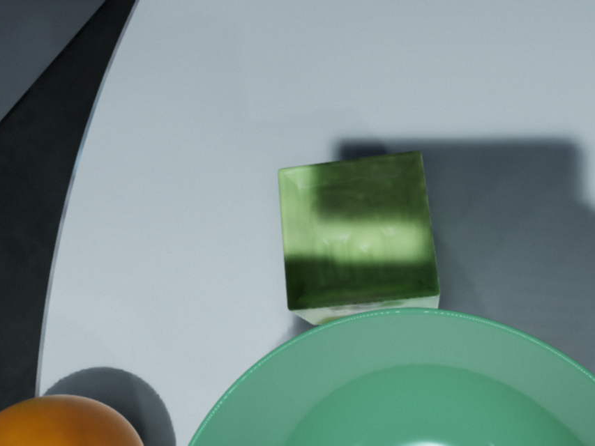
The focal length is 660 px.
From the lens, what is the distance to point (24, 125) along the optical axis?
3.995 feet

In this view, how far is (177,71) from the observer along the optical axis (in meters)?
0.331

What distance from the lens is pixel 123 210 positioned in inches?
12.49

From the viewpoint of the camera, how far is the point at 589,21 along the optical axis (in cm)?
29.8

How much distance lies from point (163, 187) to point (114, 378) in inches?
3.55

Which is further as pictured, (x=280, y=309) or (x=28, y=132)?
(x=28, y=132)

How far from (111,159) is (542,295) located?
20.8 cm

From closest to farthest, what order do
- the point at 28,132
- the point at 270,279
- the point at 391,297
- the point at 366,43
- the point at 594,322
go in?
the point at 391,297, the point at 594,322, the point at 270,279, the point at 366,43, the point at 28,132

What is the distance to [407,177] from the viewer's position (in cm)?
24.1

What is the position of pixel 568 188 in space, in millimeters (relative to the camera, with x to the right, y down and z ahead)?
(116, -15, 281)

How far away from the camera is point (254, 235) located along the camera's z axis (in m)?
0.302

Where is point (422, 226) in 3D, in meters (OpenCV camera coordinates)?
(0.044, 0.001, 0.234)

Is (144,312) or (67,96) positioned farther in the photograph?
(67,96)

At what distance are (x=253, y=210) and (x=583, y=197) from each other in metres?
0.144

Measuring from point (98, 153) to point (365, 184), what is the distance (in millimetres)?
149

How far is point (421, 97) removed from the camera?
11.96 inches

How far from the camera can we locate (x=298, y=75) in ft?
1.044
